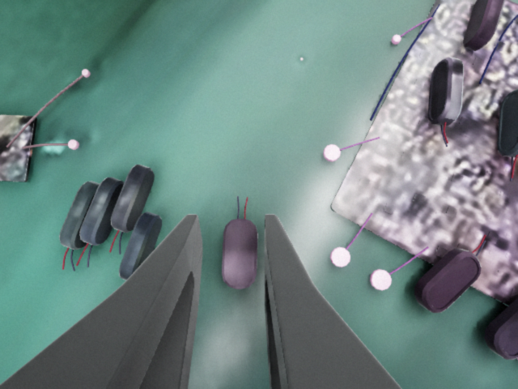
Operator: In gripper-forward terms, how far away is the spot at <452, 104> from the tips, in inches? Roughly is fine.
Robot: ~1 in.
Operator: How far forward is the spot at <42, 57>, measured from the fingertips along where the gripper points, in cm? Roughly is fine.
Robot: ~6 cm.
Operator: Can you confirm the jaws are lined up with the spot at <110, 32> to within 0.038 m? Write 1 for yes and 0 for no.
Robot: 0
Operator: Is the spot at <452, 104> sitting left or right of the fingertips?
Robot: Right.
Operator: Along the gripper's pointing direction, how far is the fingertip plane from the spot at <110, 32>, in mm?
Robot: ~65 mm.
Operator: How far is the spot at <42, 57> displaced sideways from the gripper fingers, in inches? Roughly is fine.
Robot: 3 in to the left.
